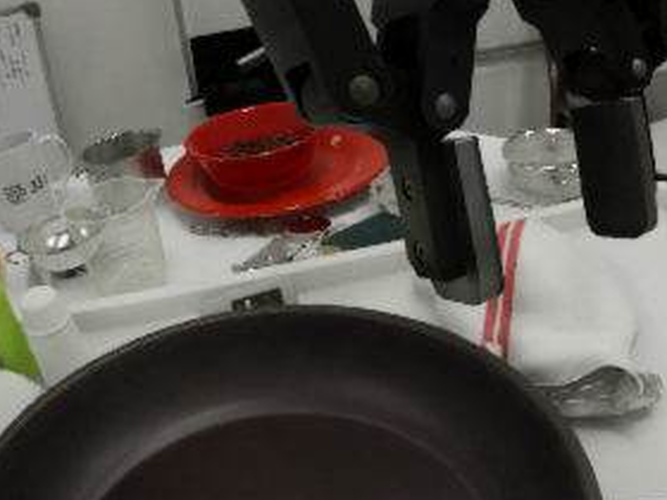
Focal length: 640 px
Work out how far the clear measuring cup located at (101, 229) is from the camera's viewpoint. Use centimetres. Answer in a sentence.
Its depth is about 49.2 centimetres.
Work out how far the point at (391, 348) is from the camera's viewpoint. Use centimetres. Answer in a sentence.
Its depth is about 38.1 centimetres.
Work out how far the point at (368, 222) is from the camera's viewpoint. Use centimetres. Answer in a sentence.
Its depth is about 57.8 centimetres.
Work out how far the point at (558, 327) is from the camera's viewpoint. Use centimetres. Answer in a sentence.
Its depth is about 37.2 centimetres.
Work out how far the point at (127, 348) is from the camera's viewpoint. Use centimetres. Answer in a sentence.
Its depth is about 38.4 centimetres.
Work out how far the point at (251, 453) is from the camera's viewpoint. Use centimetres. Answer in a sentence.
Its depth is about 37.2 centimetres.
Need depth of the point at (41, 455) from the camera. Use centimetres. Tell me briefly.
Roughly 34.1 centimetres.
